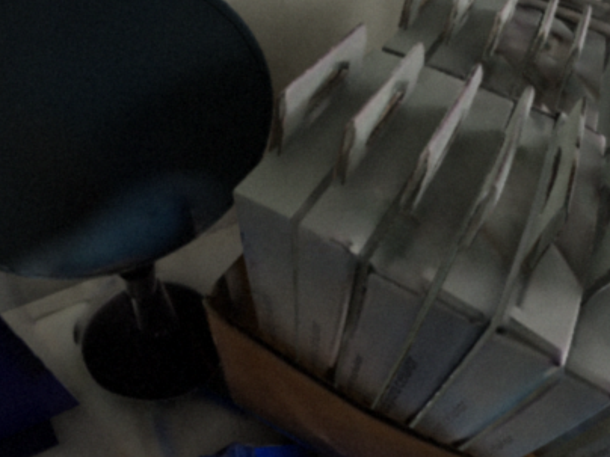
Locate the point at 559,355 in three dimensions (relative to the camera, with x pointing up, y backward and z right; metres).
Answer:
(-0.027, -0.092, 0.054)

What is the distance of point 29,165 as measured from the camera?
0.143 metres

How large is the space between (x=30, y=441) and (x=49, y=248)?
145mm

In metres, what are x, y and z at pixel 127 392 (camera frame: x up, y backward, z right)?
(-0.092, -0.248, -0.096)

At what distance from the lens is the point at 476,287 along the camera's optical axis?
106 mm

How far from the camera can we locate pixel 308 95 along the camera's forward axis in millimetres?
129

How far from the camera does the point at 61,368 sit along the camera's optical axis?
10.68 inches

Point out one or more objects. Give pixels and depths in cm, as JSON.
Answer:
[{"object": "dark round disc", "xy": [29, 154], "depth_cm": 14.0}]

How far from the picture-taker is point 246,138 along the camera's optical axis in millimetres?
179

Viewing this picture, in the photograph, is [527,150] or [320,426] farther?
[320,426]

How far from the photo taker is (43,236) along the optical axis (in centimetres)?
16.7

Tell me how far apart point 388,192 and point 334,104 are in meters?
0.039

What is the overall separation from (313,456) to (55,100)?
8.50 inches

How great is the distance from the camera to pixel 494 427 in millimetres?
130

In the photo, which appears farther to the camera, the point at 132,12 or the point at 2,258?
the point at 2,258

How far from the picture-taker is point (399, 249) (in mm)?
112

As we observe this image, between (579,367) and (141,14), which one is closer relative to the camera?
(579,367)

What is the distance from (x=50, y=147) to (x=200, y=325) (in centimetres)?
15.5
